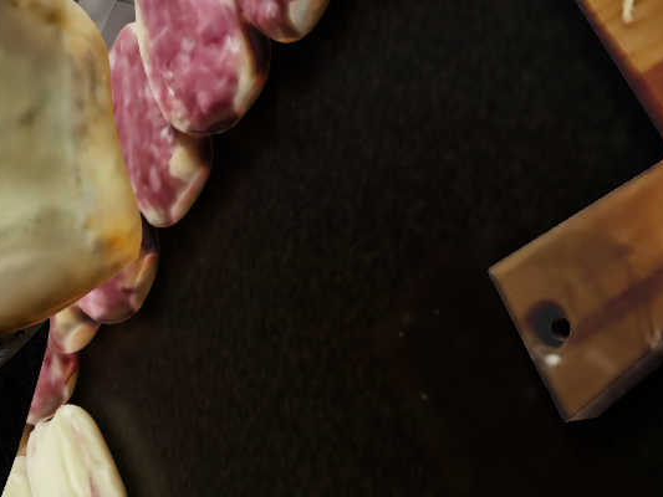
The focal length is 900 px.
[request] Relative to pixel (178, 148), how far back does pixel (29, 493) sit?
[reply] 14.1 centimetres
[request] how far apart pixel (178, 375) and pixel (389, 112)
[reply] 22.6 centimetres
[request] How far into the scene is pixel (389, 112), counting from the camera?
[reply] 40.9 centimetres
[request] Is pixel (535, 196) nearer the camera than pixel (120, 92) is? Write 1 for yes and 0 for no.
[reply] 1
[request] Camera-to-pixel (427, 372) range?
[reply] 38.5 centimetres
